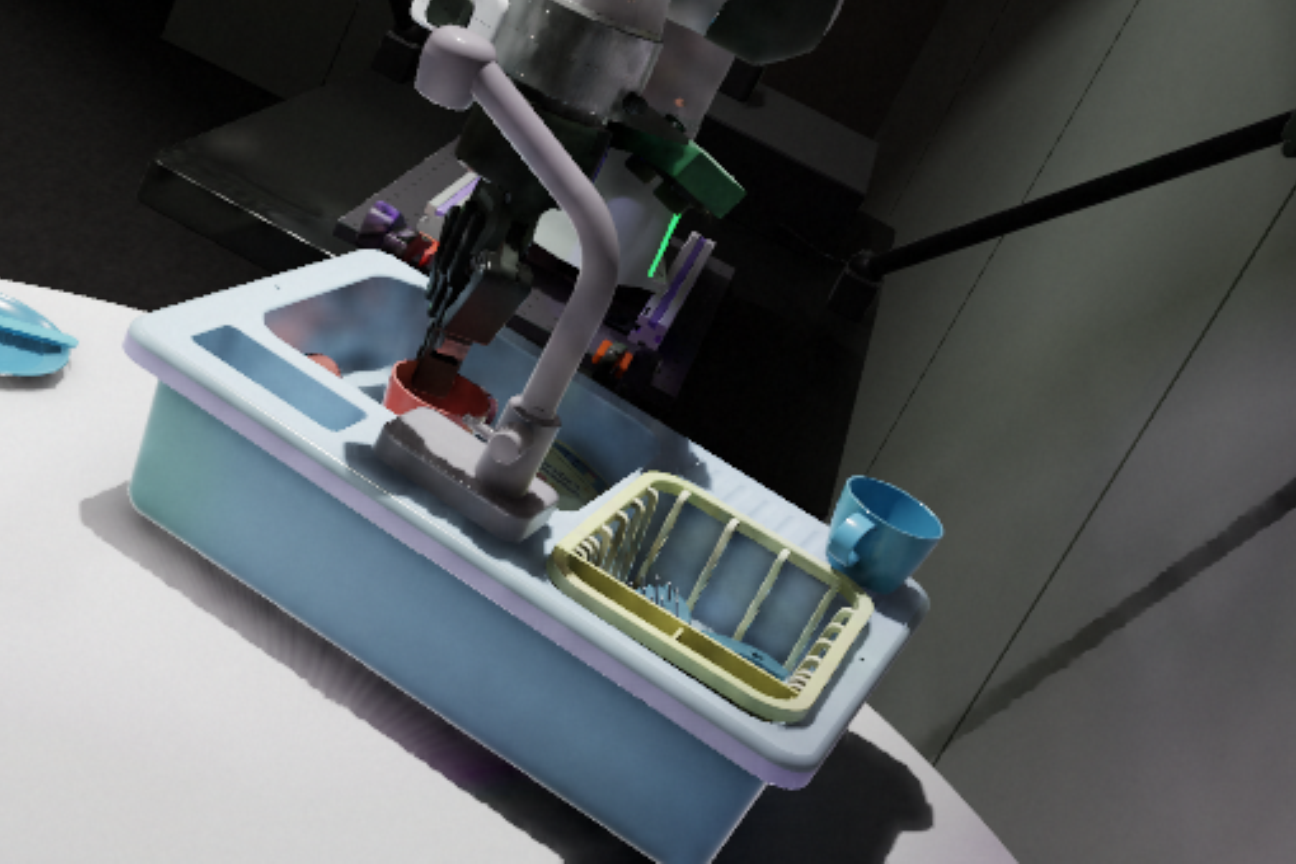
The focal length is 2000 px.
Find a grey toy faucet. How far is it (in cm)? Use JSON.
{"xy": [433, 461], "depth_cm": 94.3}
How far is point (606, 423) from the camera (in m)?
1.150
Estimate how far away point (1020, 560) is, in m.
2.616
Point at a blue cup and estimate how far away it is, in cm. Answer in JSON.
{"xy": [867, 550], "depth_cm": 105.3}
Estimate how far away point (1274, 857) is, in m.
1.622
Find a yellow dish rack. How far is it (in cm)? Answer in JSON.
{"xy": [715, 672], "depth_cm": 89.9}
